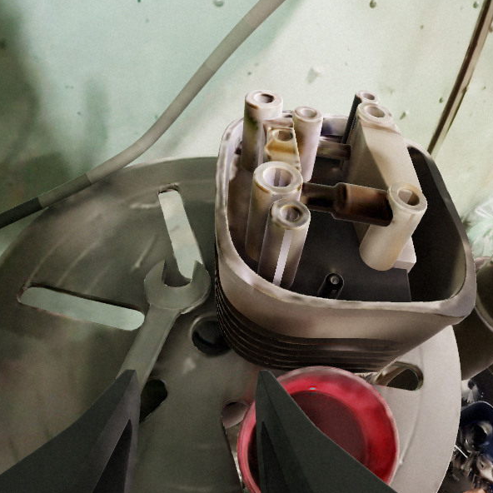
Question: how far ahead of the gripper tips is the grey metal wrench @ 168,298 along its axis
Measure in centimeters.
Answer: 7.7 centimetres.

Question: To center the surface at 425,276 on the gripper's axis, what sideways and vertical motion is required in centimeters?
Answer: Right: 10.4 centimetres / up: 0.7 centimetres.

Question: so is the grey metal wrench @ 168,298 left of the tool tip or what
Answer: Yes.

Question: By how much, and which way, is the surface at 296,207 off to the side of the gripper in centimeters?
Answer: Right: 2.9 centimetres.

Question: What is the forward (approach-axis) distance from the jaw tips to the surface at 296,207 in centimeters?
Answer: 2.8 centimetres.

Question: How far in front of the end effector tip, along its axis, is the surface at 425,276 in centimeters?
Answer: 5.5 centimetres.

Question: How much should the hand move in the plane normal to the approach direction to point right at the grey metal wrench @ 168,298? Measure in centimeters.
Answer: Left: 1.6 centimetres / down: 2.0 centimetres.

